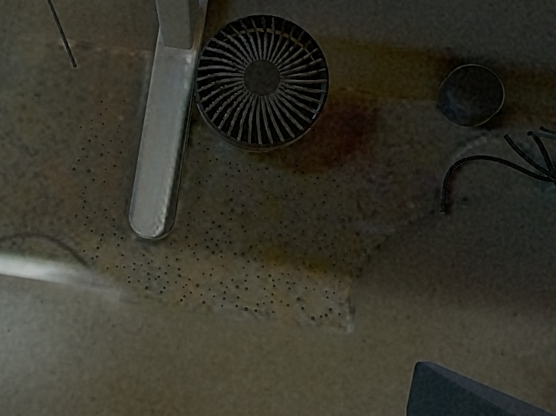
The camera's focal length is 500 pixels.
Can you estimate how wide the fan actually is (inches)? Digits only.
8.2

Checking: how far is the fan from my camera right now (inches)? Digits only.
29.5

